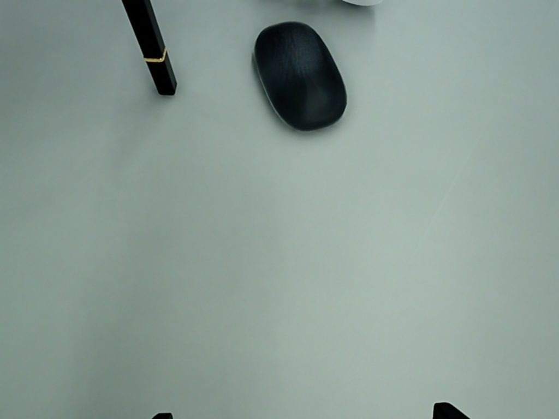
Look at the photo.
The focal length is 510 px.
(1) quick check: the spot at (411, 28) or the spot at (115, 277) closer to cam? Answer in a sentence.
Solution: Of the two, the spot at (411, 28) and the spot at (115, 277), the one nearest the camera is the spot at (115, 277).
(2) Please report the distance between the lens and the black lipstick tube at pixel (149, 47). Answer in a sentence.
Solution: The depth of the black lipstick tube at pixel (149, 47) is 359 mm.
(3) Is the black computer mouse at pixel (297, 98) more distant from the camera than 280 mm? Write 1 for yes and 0 for no.
Solution: 1
(4) Report the depth value at the spot at (352, 226). Answer in a sentence.
Solution: Along the camera's viewing axis, the spot at (352, 226) is 357 mm out.
(5) Out of the spot at (227, 394) and the spot at (461, 112), which is closer in? Answer in a sentence.
Solution: Of the spot at (227, 394) and the spot at (461, 112), nearest the camera position is the spot at (227, 394).
(6) What's the depth of the spot at (425, 25) in this frame? Answer in a sentence.
Solution: The spot at (425, 25) has a depth from the camera of 431 mm.
(7) What is the depth value of the spot at (54, 65)? Answer in a sentence.
Solution: The photo places the spot at (54, 65) at a depth of 426 mm.
(8) Find the distance between the spot at (425, 25) and the black lipstick tube at pixel (149, 47). Answer in a sentence.
Solution: The actual distance between the spot at (425, 25) and the black lipstick tube at pixel (149, 47) is close to 229 mm.
